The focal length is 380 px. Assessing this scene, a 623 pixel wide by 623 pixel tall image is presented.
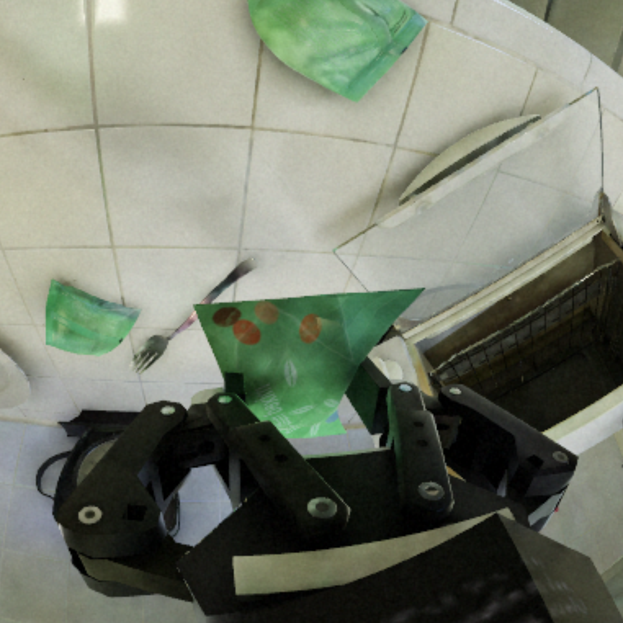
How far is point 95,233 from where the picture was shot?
0.895 ft

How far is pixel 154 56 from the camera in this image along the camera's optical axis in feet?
0.608

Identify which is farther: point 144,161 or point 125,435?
point 144,161

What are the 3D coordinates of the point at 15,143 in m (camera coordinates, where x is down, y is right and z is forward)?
(-0.127, -0.209, 0.194)

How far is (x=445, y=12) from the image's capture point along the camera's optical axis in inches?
7.69

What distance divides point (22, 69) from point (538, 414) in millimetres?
667

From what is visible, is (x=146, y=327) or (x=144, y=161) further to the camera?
(x=146, y=327)

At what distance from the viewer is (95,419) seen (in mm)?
475

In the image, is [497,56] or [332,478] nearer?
[332,478]

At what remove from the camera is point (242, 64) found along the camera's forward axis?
205mm

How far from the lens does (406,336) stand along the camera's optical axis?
1.370ft

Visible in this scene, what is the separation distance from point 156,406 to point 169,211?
0.691 ft

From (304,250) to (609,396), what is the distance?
0.318 meters

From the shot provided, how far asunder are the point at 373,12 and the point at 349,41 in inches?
0.97

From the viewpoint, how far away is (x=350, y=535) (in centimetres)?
7.0

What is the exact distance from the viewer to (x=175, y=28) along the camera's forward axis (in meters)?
0.176

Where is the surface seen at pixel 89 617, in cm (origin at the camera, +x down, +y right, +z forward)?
(42.5, -27.3, 32.8)

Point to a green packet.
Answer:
[278,368]
